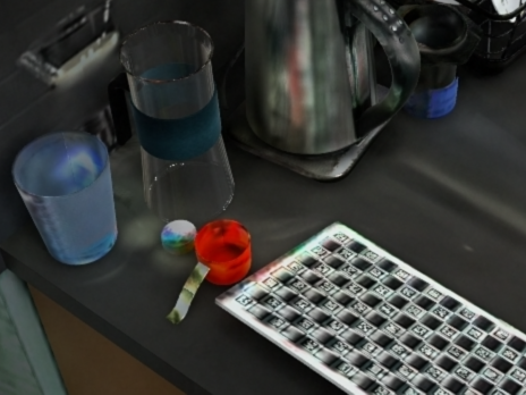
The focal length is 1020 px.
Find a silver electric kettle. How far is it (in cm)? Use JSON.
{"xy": [328, 49], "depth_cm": 106.6}
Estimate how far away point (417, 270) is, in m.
1.07
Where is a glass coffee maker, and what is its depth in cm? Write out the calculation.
Location: (187, 124)
Edges: (153, 22), (182, 219)
Size in the image = √((182 - 153)² + (219 - 22)²) = 199 px
Real size ≈ 21.6 cm
Distance from the camera = focal length × real size / size in the image = 1020 × 21.6 / 199 = 110.7 cm
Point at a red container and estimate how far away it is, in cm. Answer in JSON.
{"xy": [230, 266], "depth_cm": 102.6}
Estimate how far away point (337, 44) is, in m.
1.07
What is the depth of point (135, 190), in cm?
114.1
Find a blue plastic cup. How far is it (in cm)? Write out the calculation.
Location: (85, 226)
Edges: (44, 134), (105, 255)
Size in the image = √((105 - 44)² + (255 - 134)²) = 136 px
Real size ≈ 14.1 cm
Distance from the camera = focal length × real size / size in the image = 1020 × 14.1 / 136 = 105.8 cm
